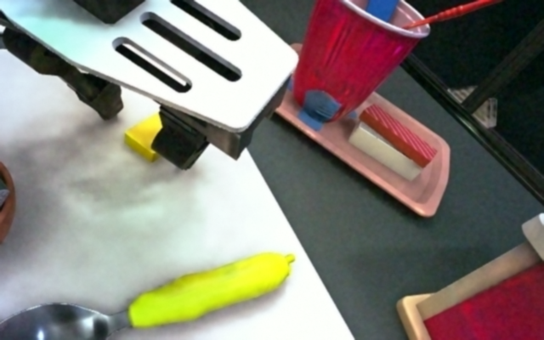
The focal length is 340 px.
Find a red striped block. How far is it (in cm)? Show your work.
Pixel: (383, 123)
Edges: (364, 109), (431, 160)
Apparent span = sqrt((431 - 364)^2 + (160 - 109)^2) = 84 px
Real span ≈ 7.5 cm
Depth = focal length * real span / apparent span = 340 * 7.5 / 84 = 30.4 cm
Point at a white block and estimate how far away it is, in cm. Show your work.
Pixel: (387, 150)
Edges: (353, 130), (416, 175)
Apparent span = sqrt((416 - 353)^2 + (175 - 130)^2) = 77 px
Real span ≈ 7.3 cm
Depth = focal length * real span / apparent span = 340 * 7.3 / 77 = 32.2 cm
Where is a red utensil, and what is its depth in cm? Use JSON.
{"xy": [449, 14], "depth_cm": 25.0}
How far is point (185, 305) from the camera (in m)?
0.16
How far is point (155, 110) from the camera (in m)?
0.26
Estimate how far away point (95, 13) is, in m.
0.12
